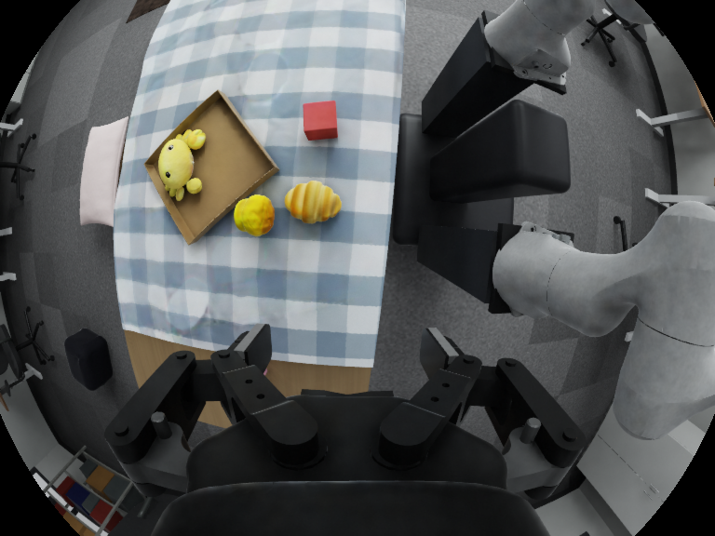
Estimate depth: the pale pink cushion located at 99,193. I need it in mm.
812 millimetres.

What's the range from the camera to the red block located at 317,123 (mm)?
356 millimetres.

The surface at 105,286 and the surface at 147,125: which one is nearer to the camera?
The surface at 147,125.

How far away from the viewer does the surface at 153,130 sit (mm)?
383 millimetres.

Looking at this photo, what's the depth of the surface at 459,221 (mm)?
977 millimetres.

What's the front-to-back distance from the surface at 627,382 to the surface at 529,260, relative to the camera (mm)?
212 millimetres.

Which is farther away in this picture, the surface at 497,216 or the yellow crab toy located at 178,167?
The surface at 497,216.

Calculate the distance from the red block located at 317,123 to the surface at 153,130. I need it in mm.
370 millimetres.

